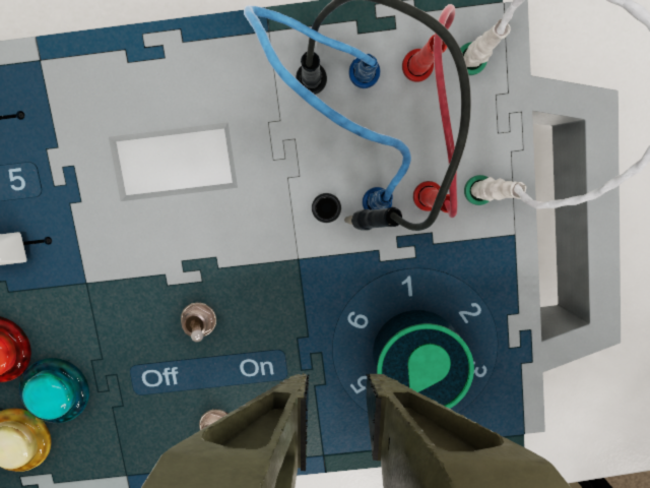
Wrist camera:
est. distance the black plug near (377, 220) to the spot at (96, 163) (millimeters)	129
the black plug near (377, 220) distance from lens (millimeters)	169
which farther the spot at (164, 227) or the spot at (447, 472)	spot at (164, 227)
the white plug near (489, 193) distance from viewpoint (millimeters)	192
